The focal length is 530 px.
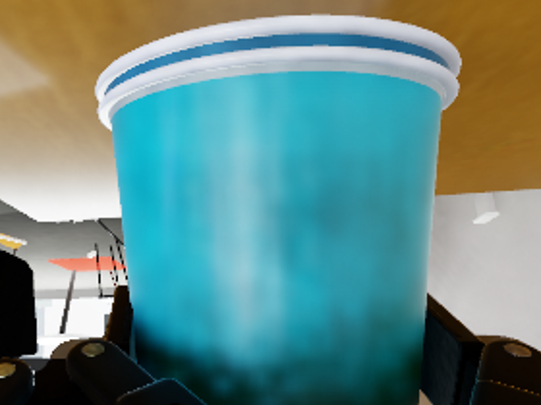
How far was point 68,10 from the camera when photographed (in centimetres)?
14.3

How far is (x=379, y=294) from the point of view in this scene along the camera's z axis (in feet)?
0.398

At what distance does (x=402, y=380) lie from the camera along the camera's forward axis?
0.128 m

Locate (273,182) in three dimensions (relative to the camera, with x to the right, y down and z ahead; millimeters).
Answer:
(-1, -4, 113)

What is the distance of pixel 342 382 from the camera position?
117 millimetres

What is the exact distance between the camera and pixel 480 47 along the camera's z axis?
0.195 metres

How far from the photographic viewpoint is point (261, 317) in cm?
11.3

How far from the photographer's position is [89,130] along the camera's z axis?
22.0 centimetres

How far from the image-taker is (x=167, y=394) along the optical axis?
3.56 inches

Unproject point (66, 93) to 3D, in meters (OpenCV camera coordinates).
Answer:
(-0.079, -0.042, 0.187)

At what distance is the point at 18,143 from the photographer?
0.738ft
